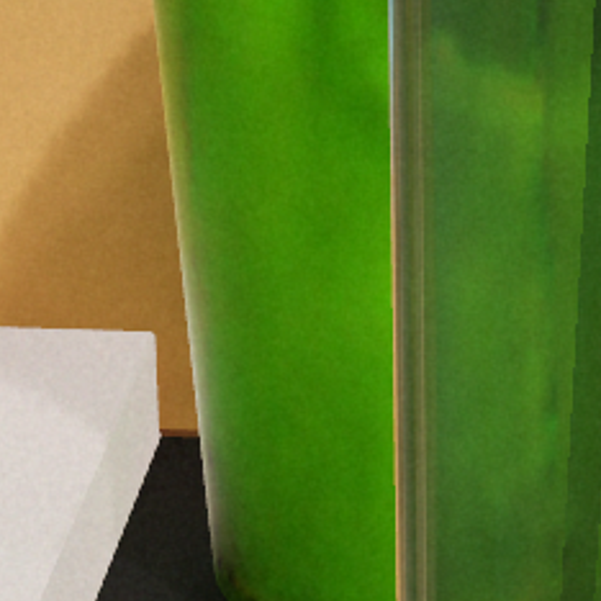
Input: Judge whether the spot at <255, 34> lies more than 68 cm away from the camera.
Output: no
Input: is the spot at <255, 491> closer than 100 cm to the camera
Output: yes
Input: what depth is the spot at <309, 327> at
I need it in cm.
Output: around 47 cm
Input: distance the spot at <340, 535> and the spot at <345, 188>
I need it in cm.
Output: around 5 cm
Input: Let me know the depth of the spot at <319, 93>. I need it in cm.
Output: around 45 cm
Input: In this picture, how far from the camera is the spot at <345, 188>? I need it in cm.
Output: around 46 cm
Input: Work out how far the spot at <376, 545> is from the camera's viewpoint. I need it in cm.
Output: around 48 cm
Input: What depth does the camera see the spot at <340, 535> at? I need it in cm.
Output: around 48 cm
